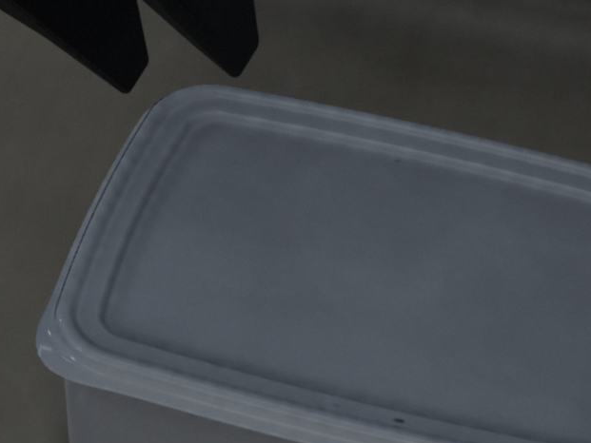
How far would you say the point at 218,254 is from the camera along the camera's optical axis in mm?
892

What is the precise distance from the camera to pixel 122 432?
0.878m

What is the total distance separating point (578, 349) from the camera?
871 mm

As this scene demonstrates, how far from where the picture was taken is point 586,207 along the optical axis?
36.02 inches

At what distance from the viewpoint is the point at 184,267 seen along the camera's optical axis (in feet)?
2.911

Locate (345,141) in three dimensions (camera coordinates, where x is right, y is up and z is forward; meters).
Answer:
(0.016, 0.025, 0.930)

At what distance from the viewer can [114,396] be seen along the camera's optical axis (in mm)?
866

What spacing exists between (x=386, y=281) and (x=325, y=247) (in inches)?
0.89

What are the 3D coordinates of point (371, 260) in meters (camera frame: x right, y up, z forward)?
(0.023, -0.011, 0.893)

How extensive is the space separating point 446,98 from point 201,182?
0.158m

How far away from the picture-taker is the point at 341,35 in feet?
3.502

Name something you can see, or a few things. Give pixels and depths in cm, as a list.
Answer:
- white plastic container lid [483,266]: 89.4 cm

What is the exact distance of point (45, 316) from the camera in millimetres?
873

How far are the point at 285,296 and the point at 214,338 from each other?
0.028 metres
